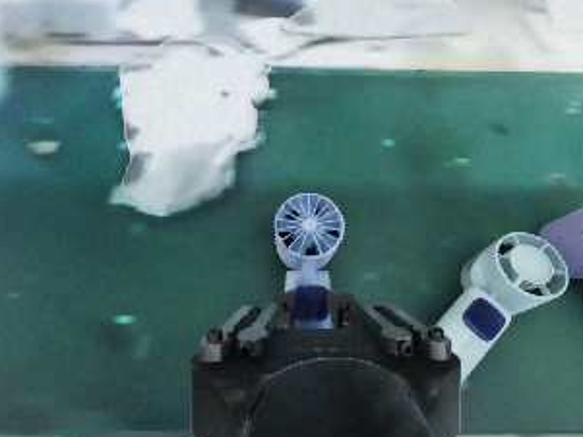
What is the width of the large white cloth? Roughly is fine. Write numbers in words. Fifteen centimetres.
